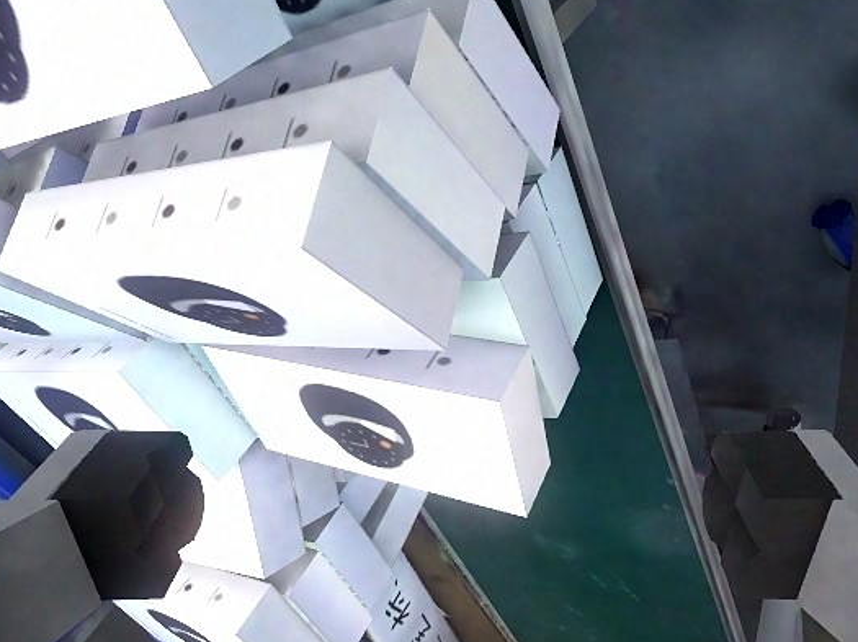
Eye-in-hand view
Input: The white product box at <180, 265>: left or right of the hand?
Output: Left
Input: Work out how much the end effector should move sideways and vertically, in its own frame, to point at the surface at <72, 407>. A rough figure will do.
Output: Left by 9 in, down by 5 in
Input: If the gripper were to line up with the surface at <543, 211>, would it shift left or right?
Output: Right
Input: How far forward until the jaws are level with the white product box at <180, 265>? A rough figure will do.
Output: Roughly 5 in
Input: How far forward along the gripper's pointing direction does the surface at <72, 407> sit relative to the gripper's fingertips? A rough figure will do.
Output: Roughly 9 in
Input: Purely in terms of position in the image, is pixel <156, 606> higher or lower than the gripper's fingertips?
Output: Lower
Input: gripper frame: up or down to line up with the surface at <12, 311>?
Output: Down
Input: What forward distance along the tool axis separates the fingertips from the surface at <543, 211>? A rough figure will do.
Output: Roughly 9 in
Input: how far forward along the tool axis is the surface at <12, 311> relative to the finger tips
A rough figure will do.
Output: Roughly 8 in
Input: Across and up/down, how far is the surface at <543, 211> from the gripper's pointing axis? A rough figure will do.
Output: Right by 1 in, down by 1 in
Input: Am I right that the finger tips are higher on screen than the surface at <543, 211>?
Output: No
